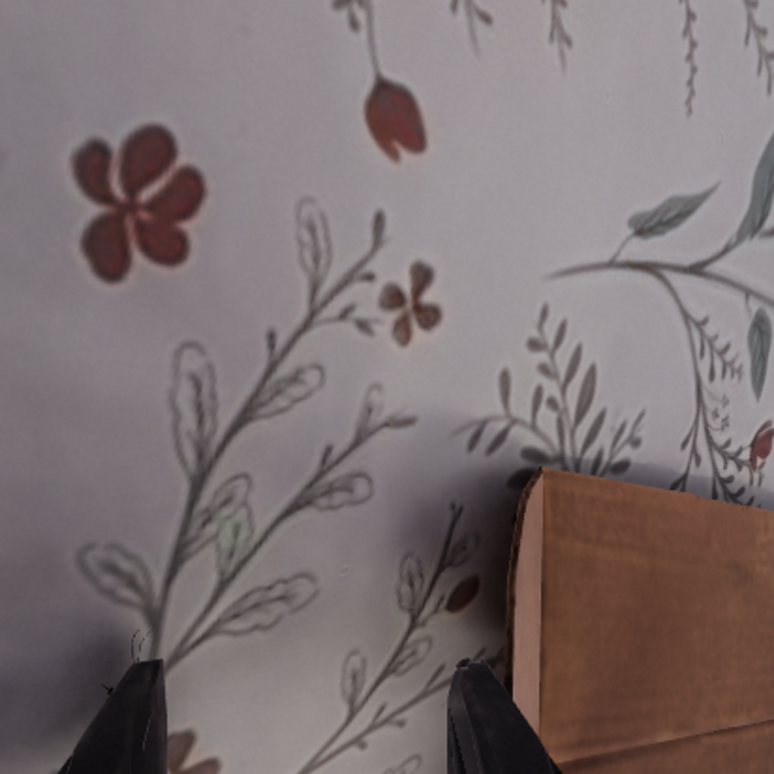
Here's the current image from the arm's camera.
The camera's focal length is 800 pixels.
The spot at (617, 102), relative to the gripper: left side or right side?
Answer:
right
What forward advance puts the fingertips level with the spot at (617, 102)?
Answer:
7.9 centimeters
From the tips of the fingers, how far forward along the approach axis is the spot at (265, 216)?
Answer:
3.5 centimeters
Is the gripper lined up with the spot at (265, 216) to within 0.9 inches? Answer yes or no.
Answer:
no
